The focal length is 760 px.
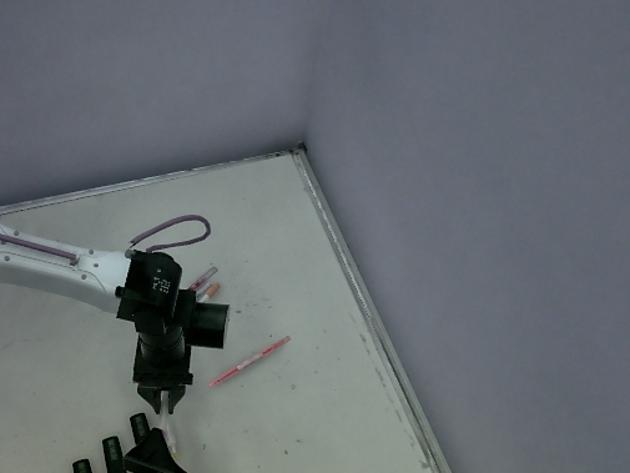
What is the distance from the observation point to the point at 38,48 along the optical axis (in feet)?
3.81

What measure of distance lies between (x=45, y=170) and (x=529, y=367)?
0.92m

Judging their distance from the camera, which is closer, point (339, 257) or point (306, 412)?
point (306, 412)

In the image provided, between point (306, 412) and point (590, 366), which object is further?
point (306, 412)

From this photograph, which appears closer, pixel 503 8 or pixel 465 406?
pixel 503 8

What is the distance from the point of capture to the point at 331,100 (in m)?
1.37

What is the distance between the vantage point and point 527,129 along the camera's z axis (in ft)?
2.73

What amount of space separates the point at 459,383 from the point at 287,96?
63.7cm

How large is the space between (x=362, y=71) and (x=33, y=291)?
26.02 inches

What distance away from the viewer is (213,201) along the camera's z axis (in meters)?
1.44

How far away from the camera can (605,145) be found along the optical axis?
2.364 feet

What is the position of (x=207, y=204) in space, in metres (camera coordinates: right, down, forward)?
(-0.202, -0.061, 1.434)

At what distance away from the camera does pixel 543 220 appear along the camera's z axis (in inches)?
33.13

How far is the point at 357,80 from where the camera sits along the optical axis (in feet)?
4.07

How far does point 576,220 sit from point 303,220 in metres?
0.71

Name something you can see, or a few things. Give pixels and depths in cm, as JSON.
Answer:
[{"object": "thin pink pen", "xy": [213, 383], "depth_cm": 122.6}]

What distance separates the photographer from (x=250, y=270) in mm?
1363

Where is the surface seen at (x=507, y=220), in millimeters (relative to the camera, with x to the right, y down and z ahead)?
(229, -19, 911)
